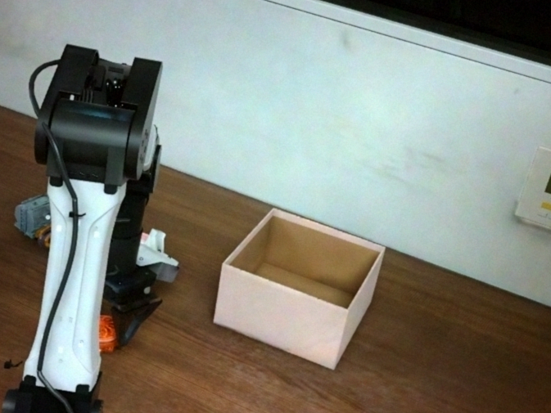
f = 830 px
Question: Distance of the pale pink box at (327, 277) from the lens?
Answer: Its depth is about 130 cm.

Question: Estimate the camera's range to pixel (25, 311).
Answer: Close to 114 cm.

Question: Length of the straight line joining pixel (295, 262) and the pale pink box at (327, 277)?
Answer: Around 5 cm, point to point.

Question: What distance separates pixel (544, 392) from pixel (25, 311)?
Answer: approx 73 cm

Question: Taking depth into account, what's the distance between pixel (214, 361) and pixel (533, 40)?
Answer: About 68 cm, straight-line.

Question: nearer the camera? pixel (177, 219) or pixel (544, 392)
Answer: Pretty sure it's pixel (544, 392).

